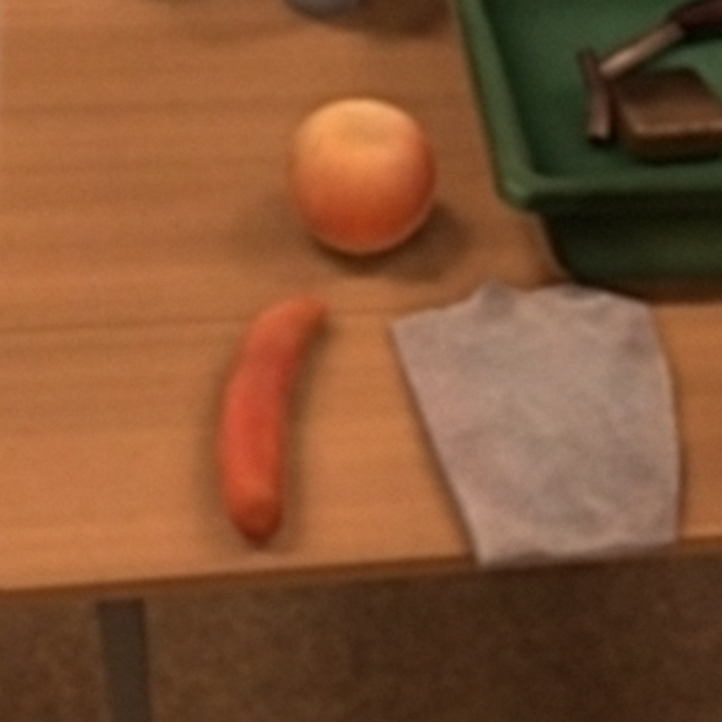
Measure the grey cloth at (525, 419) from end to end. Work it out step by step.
Real size ≈ 11.2 cm
Endpoints: (423, 430), (672, 405)
Apparent size = √((672 − 423)² + (430 − 405)²) = 250 px
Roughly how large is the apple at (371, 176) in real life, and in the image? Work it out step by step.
Real size ≈ 6.9 cm
Endpoints: (285, 176), (437, 176)
Apparent size = 437 − 285 = 152 px
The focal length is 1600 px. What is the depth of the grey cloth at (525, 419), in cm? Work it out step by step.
Distance from the camera = focal length × real size ÷ apparent size = 1600 × 11.2 ÷ 250 = 71.7 cm
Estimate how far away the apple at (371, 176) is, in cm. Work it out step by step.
Distance from the camera = focal length × real size ÷ apparent size = 1600 × 6.9 ÷ 152 = 72.6 cm
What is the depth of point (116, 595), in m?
0.637
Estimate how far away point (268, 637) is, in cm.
116.7
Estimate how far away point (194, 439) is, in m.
0.678
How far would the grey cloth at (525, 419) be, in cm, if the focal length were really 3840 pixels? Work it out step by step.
Distance from the camera = focal length × real size ÷ apparent size = 3840 × 11.2 ÷ 250 = 172.0 cm
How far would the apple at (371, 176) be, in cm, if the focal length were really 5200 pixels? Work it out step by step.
Distance from the camera = focal length × real size ÷ apparent size = 5200 × 6.9 ÷ 152 = 236.1 cm
